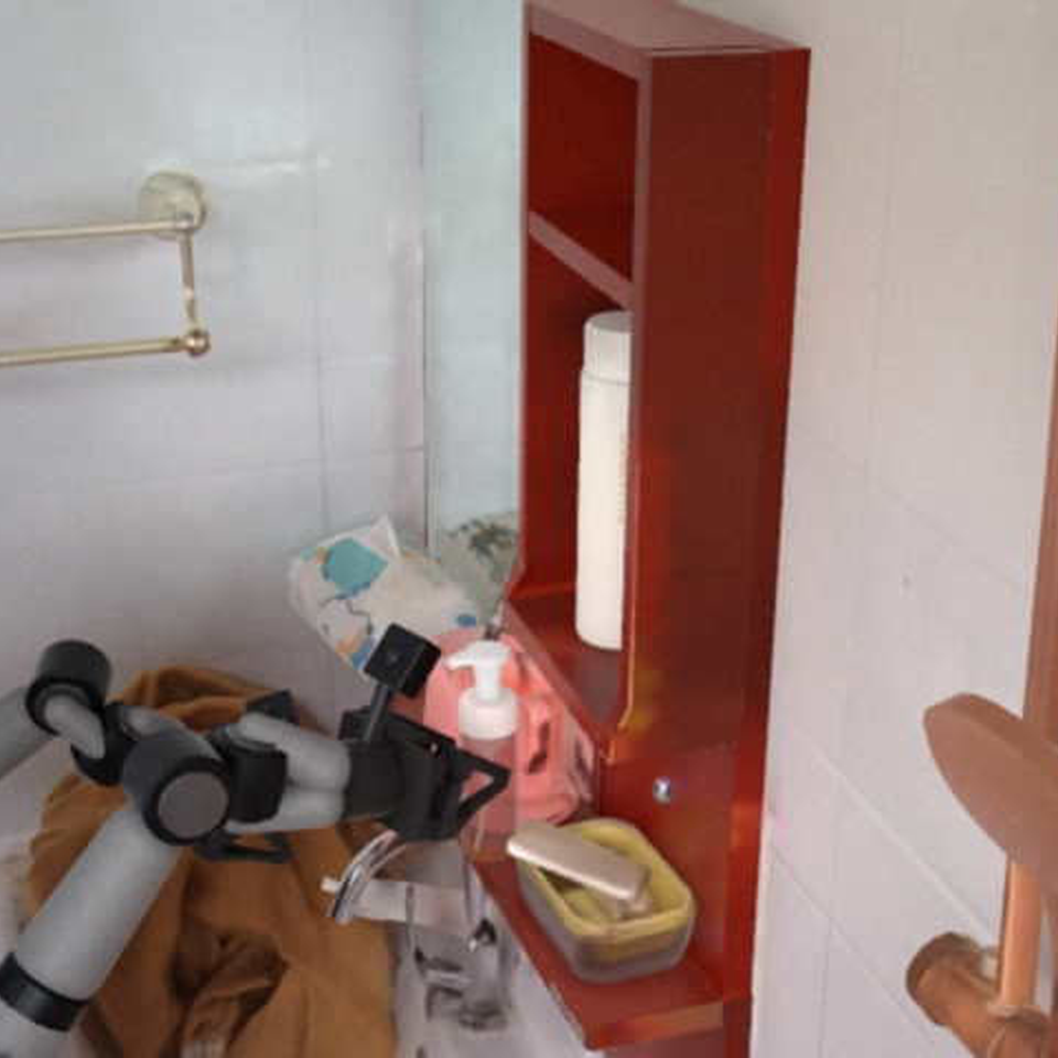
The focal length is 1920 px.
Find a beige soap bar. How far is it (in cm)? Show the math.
Position in the image: (580, 860)
Edge pixels: (515, 832), (644, 888)
Span in pixels = √((644 − 515)² + (888 − 832)²) = 141 px
Physical span ≈ 10.2 cm
Distance = focal length × physical span ÷ span in pixels = 1920 × 10.2 ÷ 141 = 138.9 cm
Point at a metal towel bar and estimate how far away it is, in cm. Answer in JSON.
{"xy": [166, 195], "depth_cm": 176.1}
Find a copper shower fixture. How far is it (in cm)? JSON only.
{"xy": [986, 759], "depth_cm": 62.3}
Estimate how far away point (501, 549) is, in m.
1.721
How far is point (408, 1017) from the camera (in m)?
1.789
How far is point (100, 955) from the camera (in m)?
1.253
